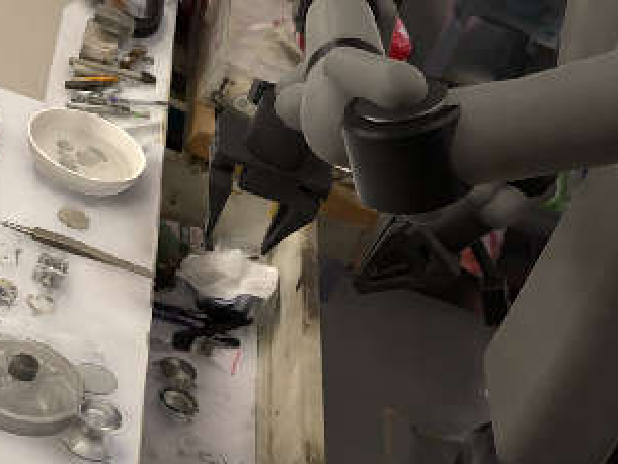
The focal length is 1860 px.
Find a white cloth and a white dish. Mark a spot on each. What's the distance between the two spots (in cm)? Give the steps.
White cloth: pixel (248, 292), depth ≈ 186.4 cm
White dish: pixel (104, 161), depth ≈ 165.0 cm
Difference across the image ≈ 13.7 cm
Depth difference = 186.4 - 165.0 = 21.4 cm
Distance = √(difference across the image² + depth difference²) = √(13.7² + 21.4²) = 25.4 cm
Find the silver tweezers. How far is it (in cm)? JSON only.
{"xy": [45, 236], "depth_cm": 153.1}
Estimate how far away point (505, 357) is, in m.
1.643
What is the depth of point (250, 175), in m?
1.554
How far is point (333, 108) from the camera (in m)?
1.284
